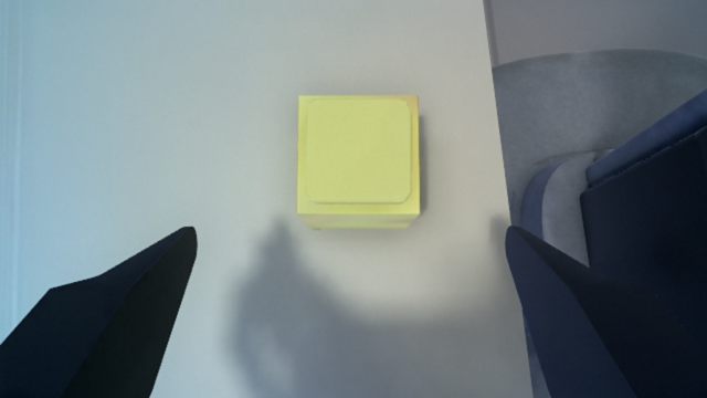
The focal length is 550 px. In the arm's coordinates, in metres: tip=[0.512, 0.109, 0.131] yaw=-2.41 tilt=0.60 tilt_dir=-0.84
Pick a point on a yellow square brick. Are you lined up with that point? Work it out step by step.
Yellow square brick: pixel (336, 133)
Where the gripper would land, going straight down: (352, 243)
Offset right in the picture ~ -0.003 m
Offset up in the picture ~ 0.025 m
Picture right, in the arm's axes = (cos(yaw), sin(yaw)) = (cos(-2.41), sin(-2.41)) = (-0.744, -0.668)
Picture up, in the arm's axes = (-sin(yaw), cos(yaw)) = (0.668, -0.744)
Move = offset right * picture right + offset up * picture up = -0.003 * (-0.744, -0.668) + 0.025 * (0.668, -0.744) = (0.019, -0.017) m
New position = tip + move = (0.512, 0.109) + (0.019, -0.017) = (0.531, 0.092) m
Distance to move = sqrt(0.019**2 + (-0.017)**2) = 0.025 m
Lined up (within 0.02 m)? 0.025 >= 0.02, so no
